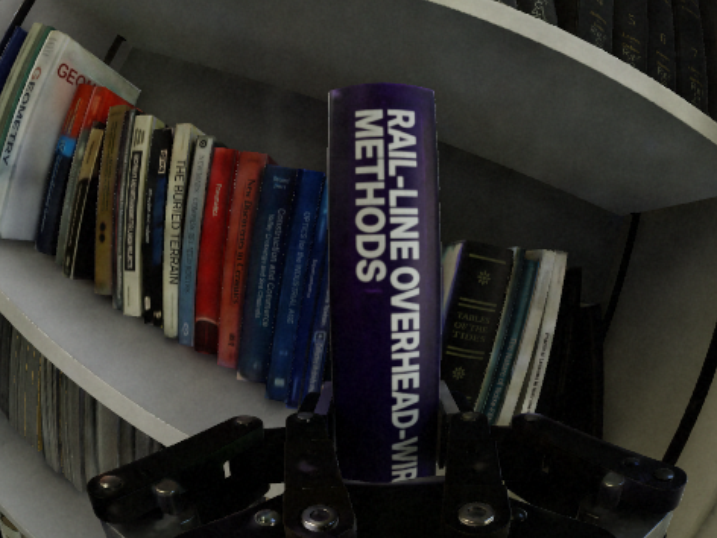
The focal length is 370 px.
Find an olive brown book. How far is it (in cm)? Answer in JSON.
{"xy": [107, 230], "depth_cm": 36.9}
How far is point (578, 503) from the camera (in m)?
0.069
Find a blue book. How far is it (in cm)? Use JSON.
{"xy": [287, 324], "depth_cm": 34.0}
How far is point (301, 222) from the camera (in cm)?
34.8
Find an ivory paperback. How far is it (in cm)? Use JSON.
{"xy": [180, 184], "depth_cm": 37.6}
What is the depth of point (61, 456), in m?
0.343
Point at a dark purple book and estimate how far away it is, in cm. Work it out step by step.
Location: (388, 357)
Edge pixels: (328, 282), (440, 282)
Span in the image = 440 - 328 = 112 px
True span ~ 3.6 cm
Depth = focal length * true span / span in the image = 370 * 3.6 / 112 = 11.9 cm
